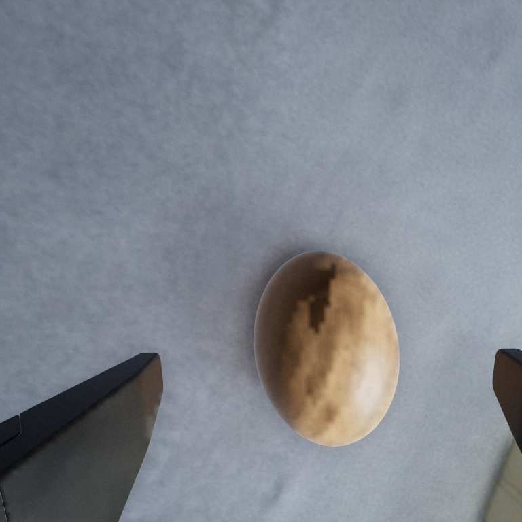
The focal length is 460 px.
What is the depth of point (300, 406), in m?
0.125
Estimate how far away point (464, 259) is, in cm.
18.0
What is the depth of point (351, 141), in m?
0.155
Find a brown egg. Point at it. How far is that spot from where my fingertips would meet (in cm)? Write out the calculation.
Where the fingertips would meet: pixel (327, 372), depth ≈ 10.8 cm
Brown egg: pixel (326, 305), depth ≈ 12.1 cm
Forward = object depth − fingertip depth = 12.1 − 10.8 = 1.3 cm
Right of the fingertips ≈ 0.1 cm
Down from the fingertips ≈ -1.4 cm
Straight-line distance = √(forward² + right² + down²) = √(1.3² + 0.1² + (-1.4)²) = 1.9 cm
